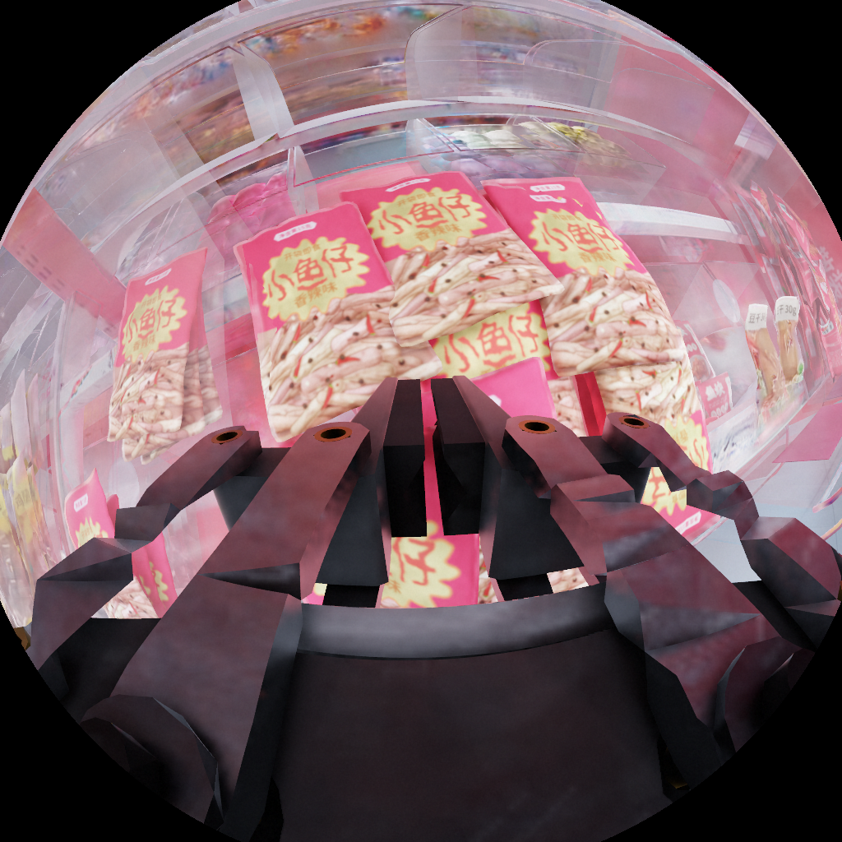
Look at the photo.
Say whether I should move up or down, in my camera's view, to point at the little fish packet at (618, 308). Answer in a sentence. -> In the wrist camera image, pointing straight at the little fish packet at (618, 308) requires the gripper to move up.
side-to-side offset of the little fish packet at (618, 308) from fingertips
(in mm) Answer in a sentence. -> I need to move sideways to line up with the little fish packet at (618, 308), and the move is 91 mm right.
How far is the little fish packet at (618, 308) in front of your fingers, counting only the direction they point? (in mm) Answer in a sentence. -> The axial distance from the jaws to the little fish packet at (618, 308) is 28 mm.
